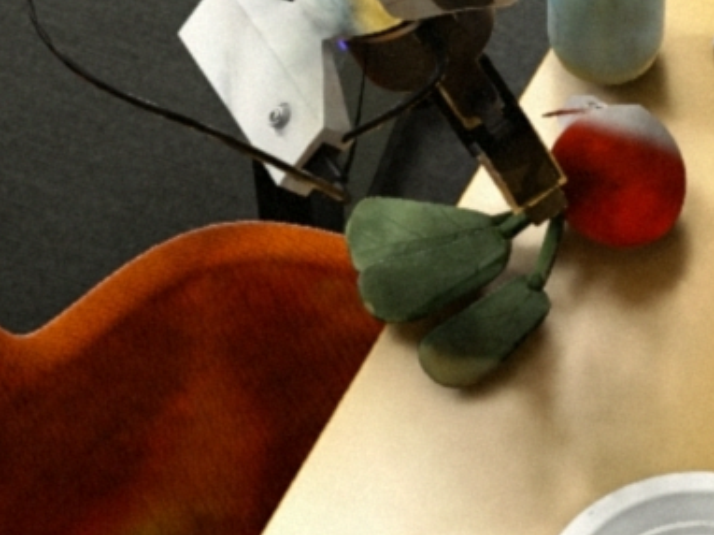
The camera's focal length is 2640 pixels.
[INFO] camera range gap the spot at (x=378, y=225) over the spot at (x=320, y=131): 21 cm
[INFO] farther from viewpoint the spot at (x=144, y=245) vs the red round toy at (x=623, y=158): the spot at (x=144, y=245)
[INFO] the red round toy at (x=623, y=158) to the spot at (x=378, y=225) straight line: 14 cm
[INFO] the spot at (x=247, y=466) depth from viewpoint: 164 cm
